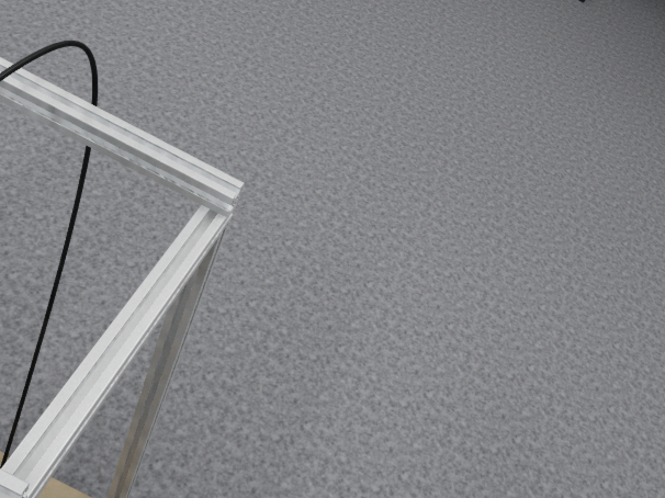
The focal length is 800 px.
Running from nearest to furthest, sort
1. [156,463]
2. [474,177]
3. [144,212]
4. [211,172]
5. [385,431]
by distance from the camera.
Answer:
1. [211,172]
2. [156,463]
3. [385,431]
4. [144,212]
5. [474,177]

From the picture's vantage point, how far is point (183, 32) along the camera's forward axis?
5.573 ft

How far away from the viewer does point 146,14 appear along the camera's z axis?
1694 millimetres

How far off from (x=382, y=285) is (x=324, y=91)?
533 mm

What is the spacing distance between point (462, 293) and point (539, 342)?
164 mm

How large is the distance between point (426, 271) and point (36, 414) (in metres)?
0.72

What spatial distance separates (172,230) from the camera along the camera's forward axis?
132.3 centimetres

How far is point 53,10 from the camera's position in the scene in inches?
62.88

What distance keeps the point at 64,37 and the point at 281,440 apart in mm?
916

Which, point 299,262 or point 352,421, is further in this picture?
point 299,262

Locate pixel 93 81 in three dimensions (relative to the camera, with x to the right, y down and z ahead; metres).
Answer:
(-0.175, -0.123, 0.588)

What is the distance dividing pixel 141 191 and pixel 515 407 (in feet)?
2.38

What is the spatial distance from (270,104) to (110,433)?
0.81 meters

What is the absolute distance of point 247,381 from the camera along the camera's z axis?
1.18 meters

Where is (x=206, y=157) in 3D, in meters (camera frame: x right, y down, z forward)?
(-0.230, -0.168, 1.468)

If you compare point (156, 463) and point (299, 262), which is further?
point (299, 262)

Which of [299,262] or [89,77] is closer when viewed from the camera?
[299,262]

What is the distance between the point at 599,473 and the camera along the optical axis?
1.29 meters

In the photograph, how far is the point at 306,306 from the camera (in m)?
1.31

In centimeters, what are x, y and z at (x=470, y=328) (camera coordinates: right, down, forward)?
(24.4, 14.1, 140.8)

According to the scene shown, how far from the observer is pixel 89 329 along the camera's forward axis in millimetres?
1147

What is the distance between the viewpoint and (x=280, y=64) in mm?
1743

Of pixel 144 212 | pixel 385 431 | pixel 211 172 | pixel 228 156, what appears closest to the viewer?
pixel 211 172
